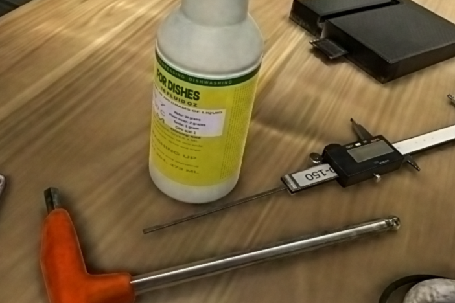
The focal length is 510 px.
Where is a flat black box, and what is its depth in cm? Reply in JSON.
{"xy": [391, 42], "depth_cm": 54.0}
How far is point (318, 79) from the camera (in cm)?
51.6
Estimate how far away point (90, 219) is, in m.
0.350
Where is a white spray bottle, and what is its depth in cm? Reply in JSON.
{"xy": [185, 149], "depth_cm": 33.8}
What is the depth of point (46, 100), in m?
0.445
